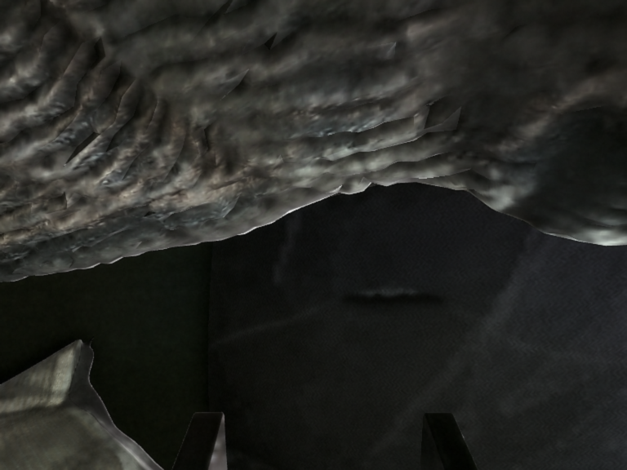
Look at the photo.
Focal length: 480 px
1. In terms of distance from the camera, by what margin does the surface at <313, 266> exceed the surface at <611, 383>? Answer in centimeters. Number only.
8.7
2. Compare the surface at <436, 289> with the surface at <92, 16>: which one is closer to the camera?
surface at <92, 16>
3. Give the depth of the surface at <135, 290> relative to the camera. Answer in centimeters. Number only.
44.5
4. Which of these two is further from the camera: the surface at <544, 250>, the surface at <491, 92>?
surface at <544, 250>
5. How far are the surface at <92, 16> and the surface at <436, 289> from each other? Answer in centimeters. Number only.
26.4
